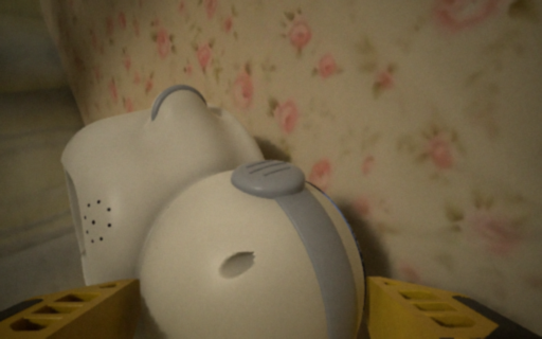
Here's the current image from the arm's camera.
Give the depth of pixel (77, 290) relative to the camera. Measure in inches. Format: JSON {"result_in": 5.3}
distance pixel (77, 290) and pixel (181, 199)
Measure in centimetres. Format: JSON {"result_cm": 4.6}
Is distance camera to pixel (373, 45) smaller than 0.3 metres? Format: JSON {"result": true}
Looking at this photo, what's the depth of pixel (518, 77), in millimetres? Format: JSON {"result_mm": 142}
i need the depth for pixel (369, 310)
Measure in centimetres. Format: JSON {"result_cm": 14.9}
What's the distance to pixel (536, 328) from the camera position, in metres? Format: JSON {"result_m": 0.152}
